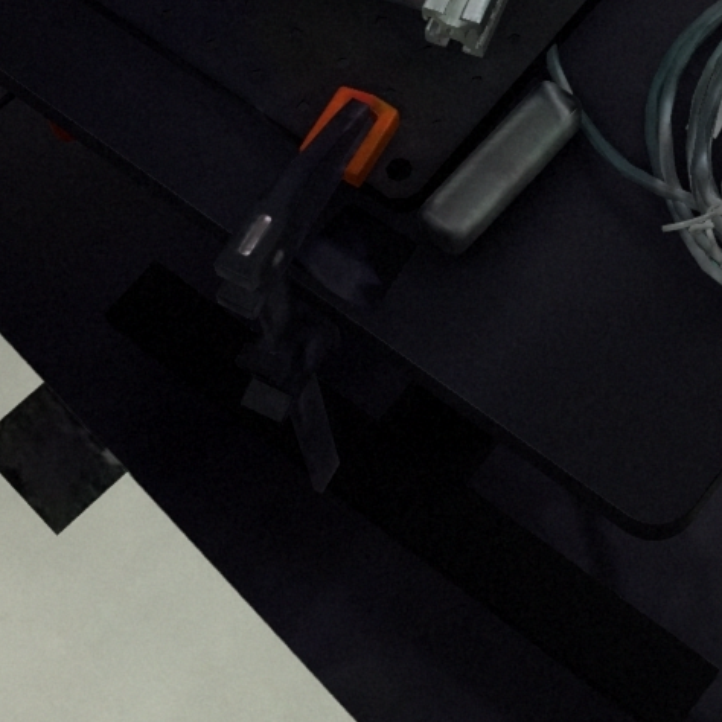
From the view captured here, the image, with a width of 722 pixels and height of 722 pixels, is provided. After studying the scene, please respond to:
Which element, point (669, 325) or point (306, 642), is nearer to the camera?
point (669, 325)

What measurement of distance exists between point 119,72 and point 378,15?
114mm

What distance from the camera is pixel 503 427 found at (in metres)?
0.680

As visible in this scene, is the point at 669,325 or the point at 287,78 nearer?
the point at 669,325

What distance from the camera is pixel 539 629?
4.390ft

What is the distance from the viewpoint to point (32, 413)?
67.1cm

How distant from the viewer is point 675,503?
0.661 m

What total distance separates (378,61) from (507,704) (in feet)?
2.566

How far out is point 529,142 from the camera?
701mm

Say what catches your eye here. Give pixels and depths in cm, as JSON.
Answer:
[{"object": "grey rounded bar", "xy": [454, 215], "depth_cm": 69.3}]

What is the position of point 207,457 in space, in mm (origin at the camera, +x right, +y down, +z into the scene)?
(-128, 81, 1512)

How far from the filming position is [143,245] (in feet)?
5.248

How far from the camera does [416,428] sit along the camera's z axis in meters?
1.411

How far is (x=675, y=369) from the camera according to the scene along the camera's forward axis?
68.1 centimetres

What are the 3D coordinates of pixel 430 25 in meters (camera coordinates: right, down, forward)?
(0.028, -0.138, 0.728)

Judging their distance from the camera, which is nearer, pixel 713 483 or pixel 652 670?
pixel 713 483

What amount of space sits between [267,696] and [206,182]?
223mm

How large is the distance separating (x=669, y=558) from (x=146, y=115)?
31.83 inches
